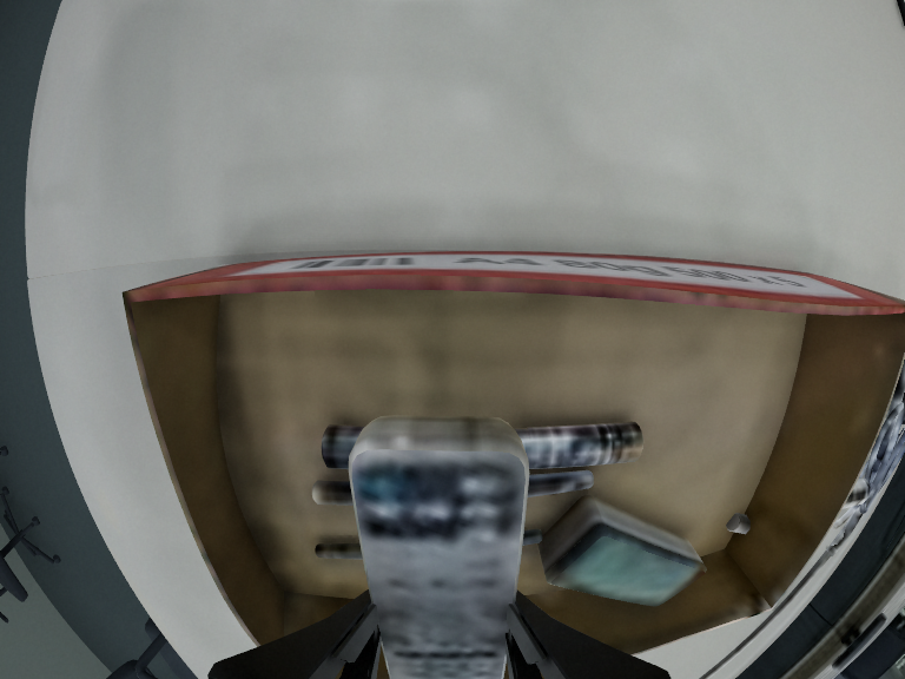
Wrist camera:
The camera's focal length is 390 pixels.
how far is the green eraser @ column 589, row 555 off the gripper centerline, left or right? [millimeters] right: 71 mm
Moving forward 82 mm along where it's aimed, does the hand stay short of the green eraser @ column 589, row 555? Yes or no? no
